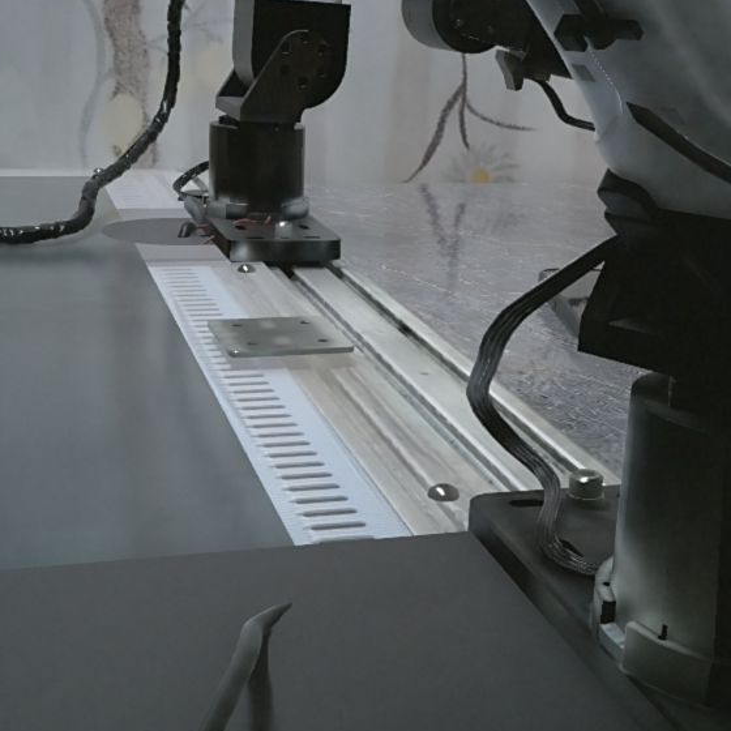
Along the camera's viewing axis, the point at [95, 431] is 471 millimeters out.
A string stretched from the metal plate at [236, 345] to the point at [5, 465] would measure 161 millimeters.
The camera is separated from the metal plate at [236, 345] by 576 millimeters.
The point at [231, 204] sits deeper in the scene than the point at [5, 465], by 400 millimeters.
In the real scene, the point at [11, 373] and the point at [95, 431] are separated by 83 millimeters, point to point.
